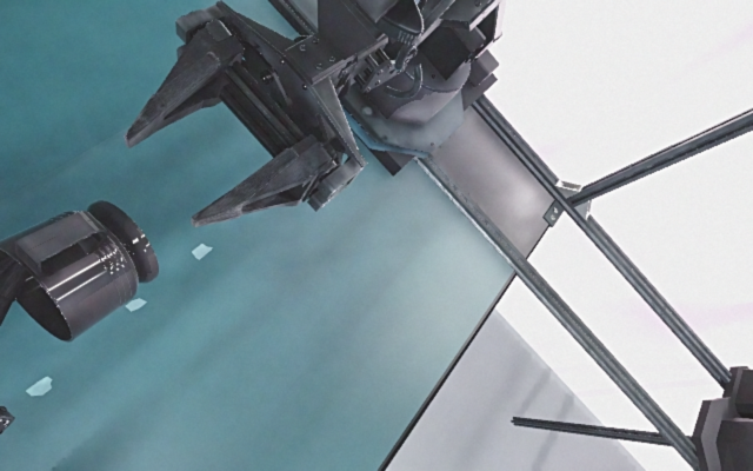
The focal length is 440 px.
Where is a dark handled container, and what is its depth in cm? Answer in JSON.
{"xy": [94, 254], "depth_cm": 27.2}
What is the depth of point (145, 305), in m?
0.448
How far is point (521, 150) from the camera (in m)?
0.720
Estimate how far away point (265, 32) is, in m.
0.294
